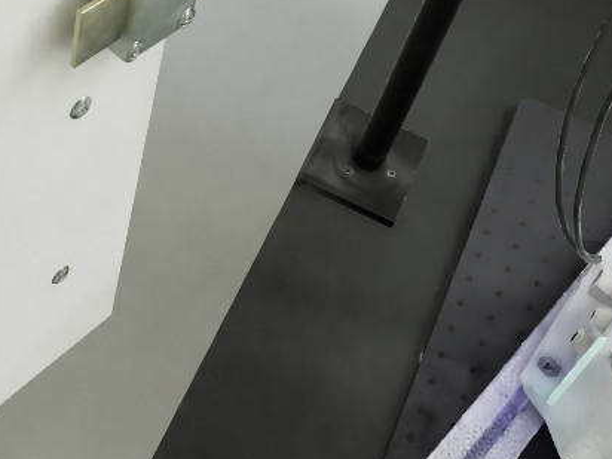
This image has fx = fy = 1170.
[INFO] spatial distance point (354, 144) to point (153, 181) (cm): 130
[INFO] point-to-point distance point (164, 205)–point (597, 401) (cm): 152
[INFO] point (253, 256)–point (486, 125) distance (cm): 119
[INFO] point (486, 125) or point (153, 181) nearer camera: point (486, 125)
[INFO] farthest of point (354, 144) and point (597, 401): point (354, 144)
[INFO] depth of point (253, 256) (cm): 220
[INFO] point (534, 256) distance from lens (cm): 96
